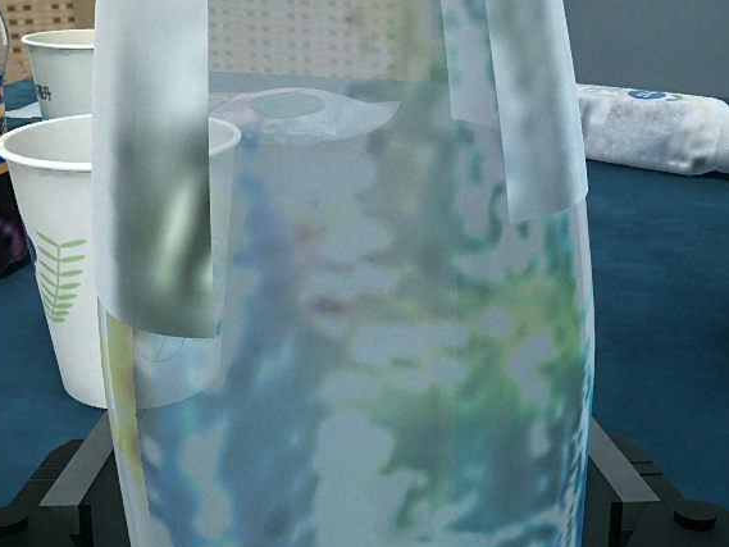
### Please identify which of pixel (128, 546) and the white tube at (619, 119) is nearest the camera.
Pixel (128, 546)

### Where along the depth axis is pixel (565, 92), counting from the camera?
10.1 cm

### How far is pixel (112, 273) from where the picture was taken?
9.9 cm

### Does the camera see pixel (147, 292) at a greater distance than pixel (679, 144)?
No

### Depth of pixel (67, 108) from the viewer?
48.8 cm

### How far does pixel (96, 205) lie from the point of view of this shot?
10.2 cm

